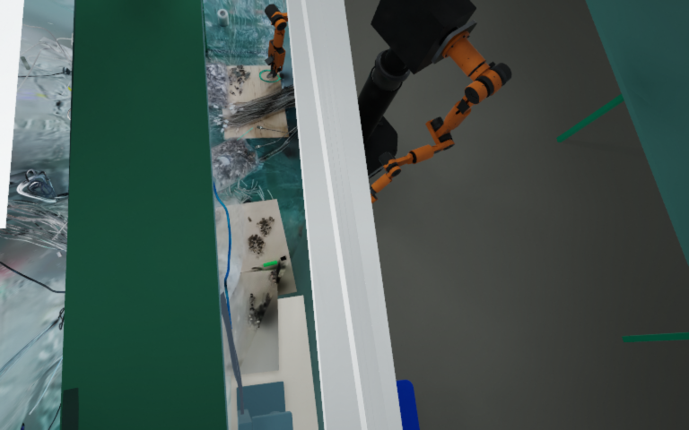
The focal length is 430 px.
In this picture, how far from the camera is the spot at (x=375, y=133)? 8.5 ft
At what distance from the camera does the light wooden board at pixel (x=249, y=90) appear? 6.8 ft
Tell me the distance between the camera and the flat board at pixel (x=254, y=349). 5.6 ft
